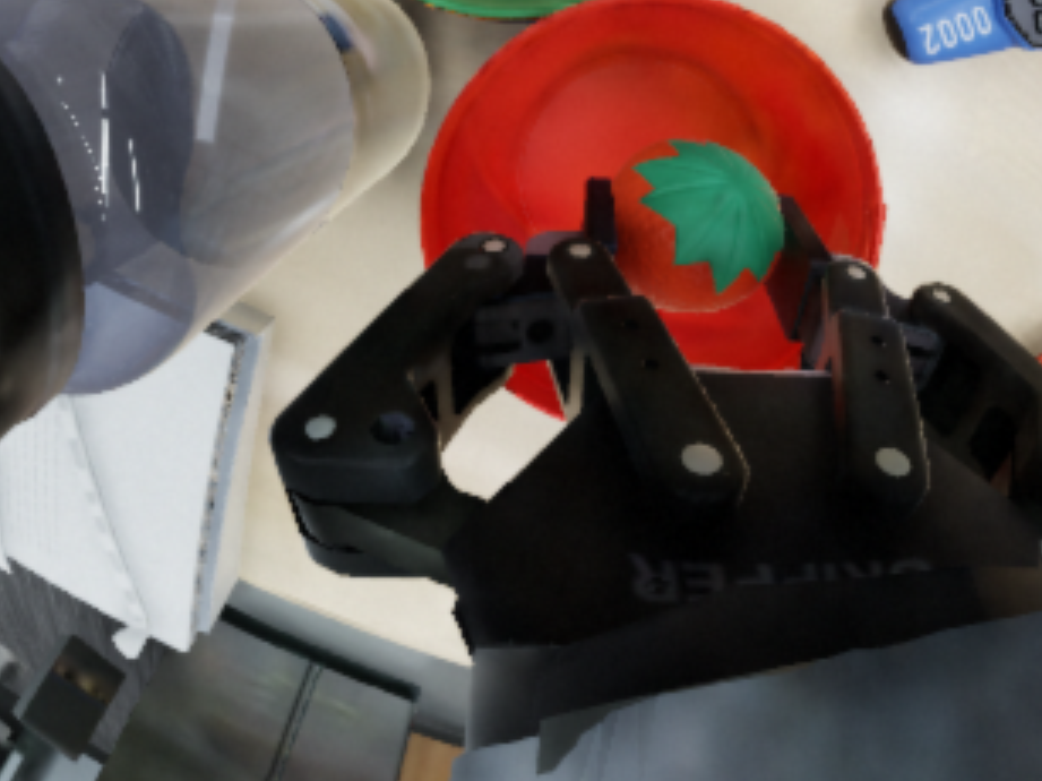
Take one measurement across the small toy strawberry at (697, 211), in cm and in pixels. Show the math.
True size: about 4.0 cm
Opposite edges: (697, 139), (697, 312)
Size in pixels = 312 - 139 = 173 px
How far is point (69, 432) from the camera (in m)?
0.253
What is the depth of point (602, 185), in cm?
15.1
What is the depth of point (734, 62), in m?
0.201
